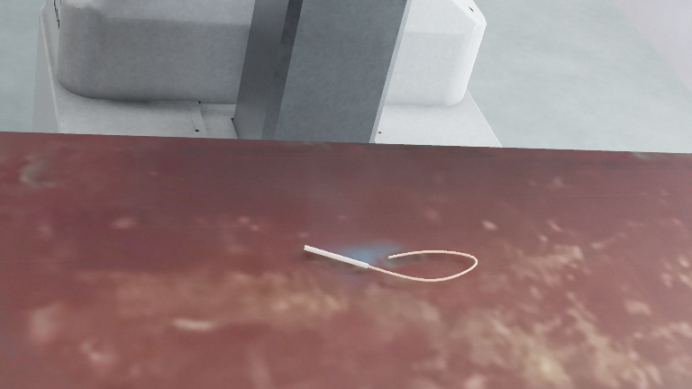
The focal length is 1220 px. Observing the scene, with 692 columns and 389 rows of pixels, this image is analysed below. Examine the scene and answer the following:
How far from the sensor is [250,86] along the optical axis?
1.271m

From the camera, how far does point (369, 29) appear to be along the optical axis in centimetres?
117.2

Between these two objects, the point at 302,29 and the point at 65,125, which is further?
the point at 65,125

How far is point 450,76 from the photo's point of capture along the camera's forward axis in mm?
1429

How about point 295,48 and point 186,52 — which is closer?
point 295,48

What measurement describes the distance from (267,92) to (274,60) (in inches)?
1.52

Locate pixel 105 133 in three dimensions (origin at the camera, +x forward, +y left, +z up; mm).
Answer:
(1273, 250, 63)

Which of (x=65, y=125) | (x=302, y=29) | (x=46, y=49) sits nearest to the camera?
(x=302, y=29)

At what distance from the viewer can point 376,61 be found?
1.198 metres

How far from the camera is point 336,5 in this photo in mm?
1145

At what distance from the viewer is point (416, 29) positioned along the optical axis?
137.4 cm

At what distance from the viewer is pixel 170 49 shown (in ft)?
4.275

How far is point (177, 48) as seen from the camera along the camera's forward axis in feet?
4.278

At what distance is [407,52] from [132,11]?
0.318 metres

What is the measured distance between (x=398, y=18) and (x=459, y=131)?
0.906 ft

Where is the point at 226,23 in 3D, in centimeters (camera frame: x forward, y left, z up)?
(130.1, 12.7, 18.1)

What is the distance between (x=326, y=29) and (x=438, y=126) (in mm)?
298
